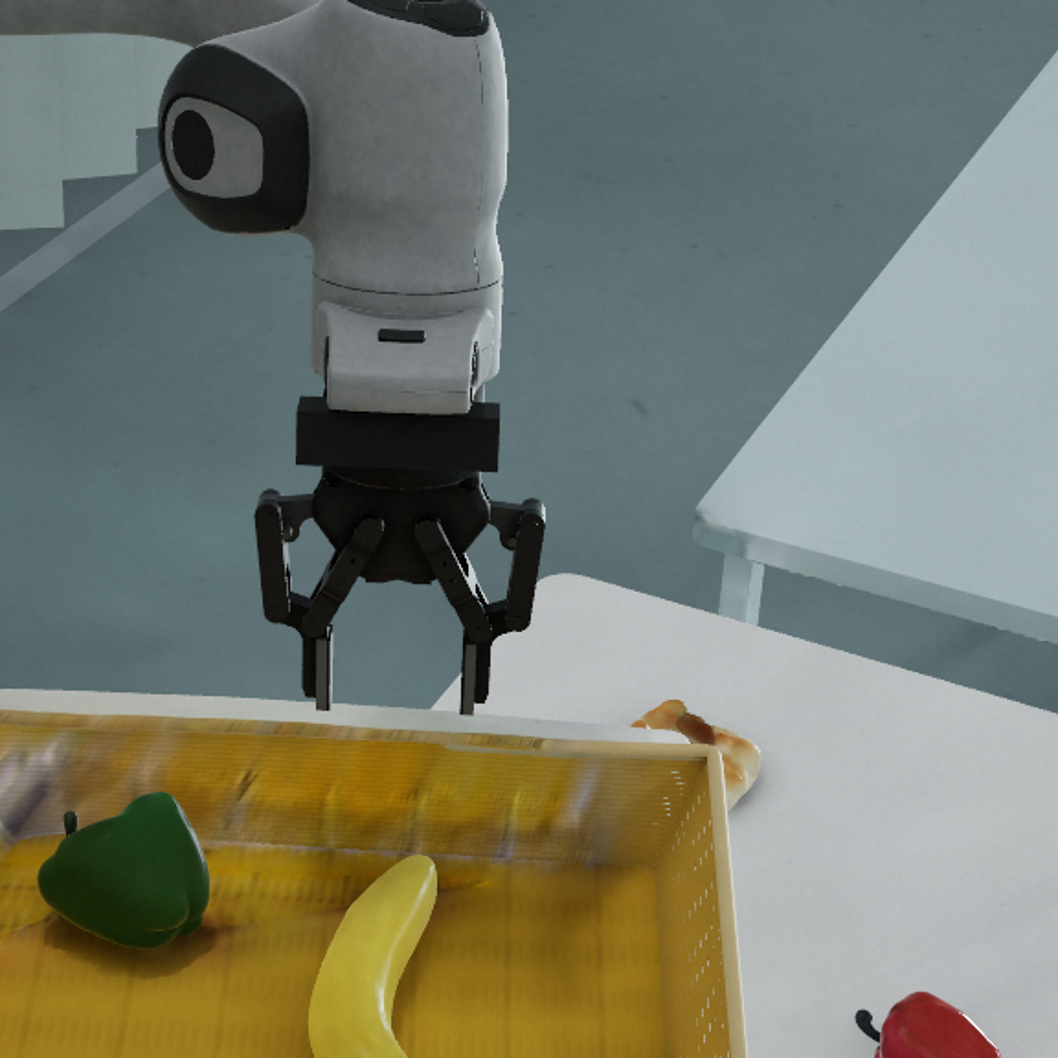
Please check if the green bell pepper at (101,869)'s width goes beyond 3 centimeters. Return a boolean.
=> True
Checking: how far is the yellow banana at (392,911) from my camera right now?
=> ~150 centimeters.
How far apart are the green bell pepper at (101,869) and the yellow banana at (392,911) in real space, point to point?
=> ~14 centimeters.
